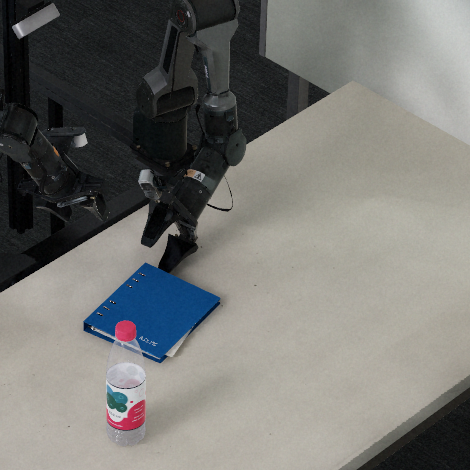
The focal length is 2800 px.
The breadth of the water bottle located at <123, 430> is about 6 centimeters.
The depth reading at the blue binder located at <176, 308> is 470 centimeters.
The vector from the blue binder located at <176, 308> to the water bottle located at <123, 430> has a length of 34 centimeters.
